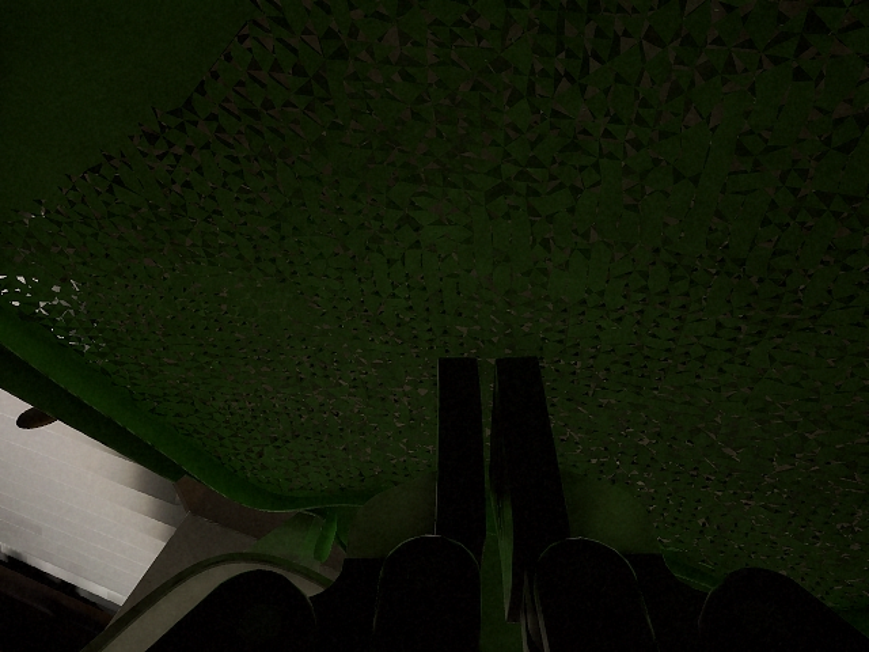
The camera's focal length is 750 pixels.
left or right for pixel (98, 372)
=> left
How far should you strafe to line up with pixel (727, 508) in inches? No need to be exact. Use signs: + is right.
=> +2
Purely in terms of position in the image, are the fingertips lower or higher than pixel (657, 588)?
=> higher
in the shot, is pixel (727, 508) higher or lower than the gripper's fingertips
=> lower
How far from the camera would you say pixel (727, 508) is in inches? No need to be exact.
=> 7
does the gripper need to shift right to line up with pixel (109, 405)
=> nope
